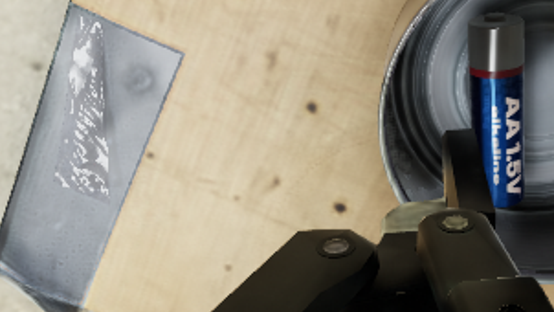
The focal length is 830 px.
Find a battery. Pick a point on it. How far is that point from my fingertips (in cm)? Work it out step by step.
Where the fingertips would meet: pixel (539, 170), depth: about 17.3 cm
Battery: pixel (487, 107), depth: about 20.8 cm
Forward = object depth - fingertip depth = 20.8 - 17.3 = 3.5 cm
Right of the fingertips: about -0.7 cm
Down from the fingertips: about -1.6 cm
Straight-line distance = sqrt(forward^2 + right^2 + down^2) = sqrt(3.5^2 + (-0.7)^2 + (-1.6)^2) = 3.9 cm
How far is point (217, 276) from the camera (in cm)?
24.6
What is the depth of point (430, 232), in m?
0.125
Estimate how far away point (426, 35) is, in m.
0.216
